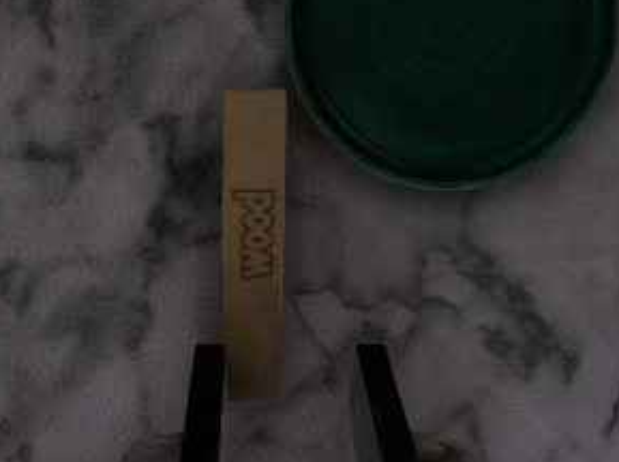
The distance separating the wooden block at pixel column 255, row 291 and the surface at column 607, row 5 is roughly 12 cm.
The distance separating the surface at column 39, row 253 and the surface at column 300, row 195 is roughly 7 cm.
The distance separating the surface at column 397, row 253 and the surface at column 185, row 118 is roughly 7 cm.
The distance separating the surface at column 551, row 371 and the surface at column 245, row 103 is roughly 11 cm.
The surface at column 607, row 5 appears at a camera distance of 19 cm.
Comparing the surface at column 245, row 103 with the surface at column 185, row 118, the object at greater depth is the surface at column 185, row 118.
The camera sees the wooden block at pixel column 255, row 291 at a depth of 16 cm.
